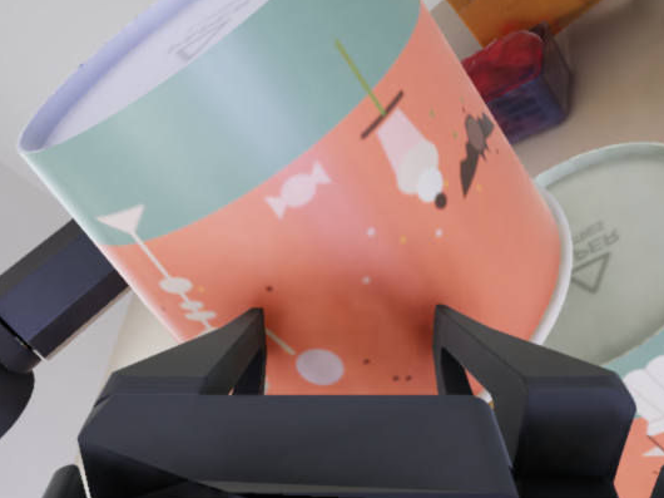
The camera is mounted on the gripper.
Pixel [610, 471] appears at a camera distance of 116 mm.
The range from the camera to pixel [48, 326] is 561 mm.
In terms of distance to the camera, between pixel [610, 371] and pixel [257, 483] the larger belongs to pixel [610, 371].
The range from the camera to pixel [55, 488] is 89 mm.
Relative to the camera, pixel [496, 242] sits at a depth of 194 mm.
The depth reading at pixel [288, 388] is 196 mm.
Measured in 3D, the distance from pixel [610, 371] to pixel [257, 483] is 68 mm.
